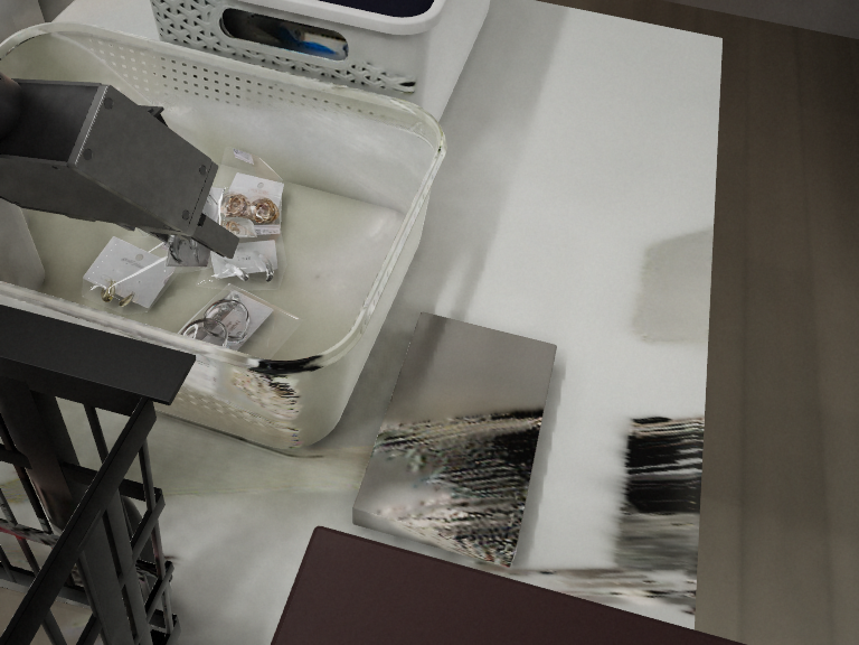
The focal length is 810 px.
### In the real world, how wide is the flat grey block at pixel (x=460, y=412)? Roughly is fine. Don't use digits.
eleven centimetres

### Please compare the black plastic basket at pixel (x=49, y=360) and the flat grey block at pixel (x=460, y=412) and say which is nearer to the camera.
the black plastic basket

